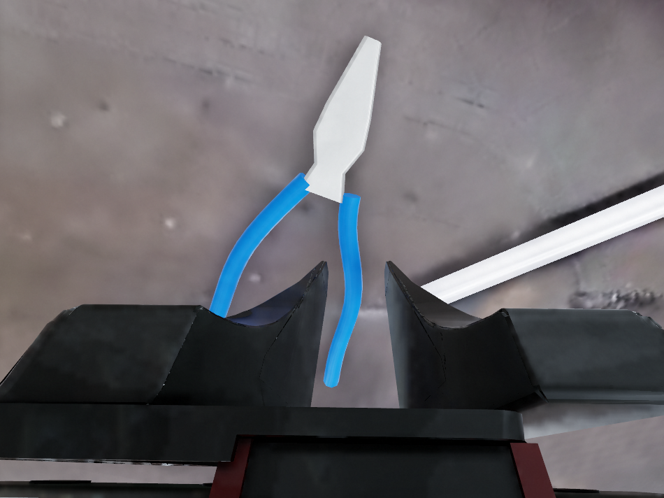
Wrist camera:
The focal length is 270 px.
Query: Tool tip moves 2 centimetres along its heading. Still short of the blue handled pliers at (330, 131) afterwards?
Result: yes
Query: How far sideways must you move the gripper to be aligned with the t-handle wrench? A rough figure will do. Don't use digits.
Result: ten centimetres right
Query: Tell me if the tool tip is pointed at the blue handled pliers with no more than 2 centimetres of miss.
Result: no
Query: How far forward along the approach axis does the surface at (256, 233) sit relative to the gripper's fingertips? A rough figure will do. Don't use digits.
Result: one centimetre
